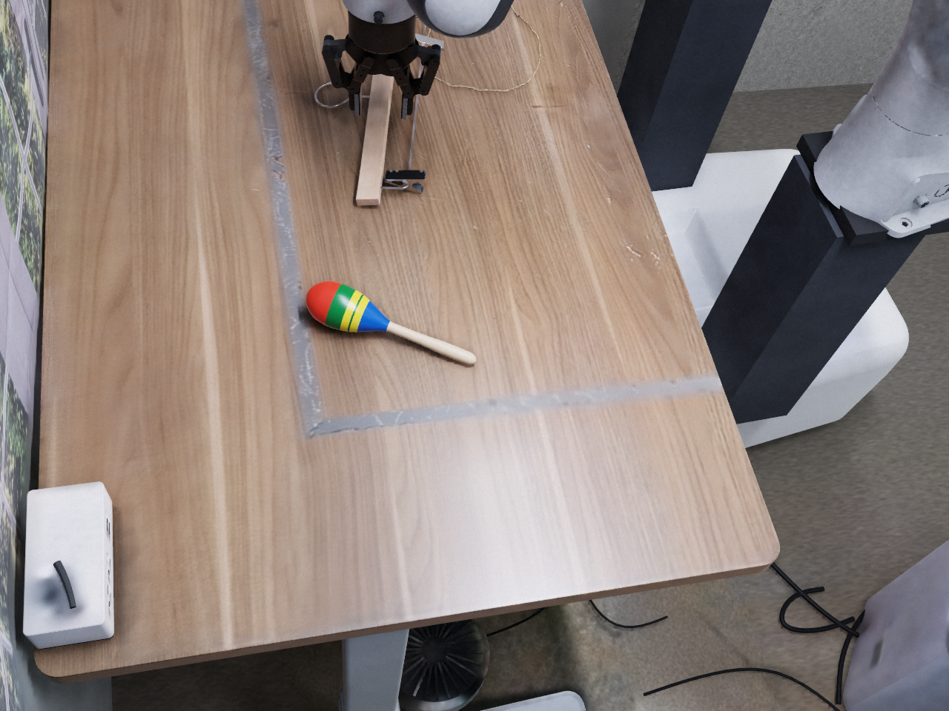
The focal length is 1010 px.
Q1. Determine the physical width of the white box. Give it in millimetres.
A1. I'd estimate 76mm.

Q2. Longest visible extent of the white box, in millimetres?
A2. It's 145mm long.

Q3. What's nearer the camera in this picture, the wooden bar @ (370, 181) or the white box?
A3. Pretty sure it's the white box.

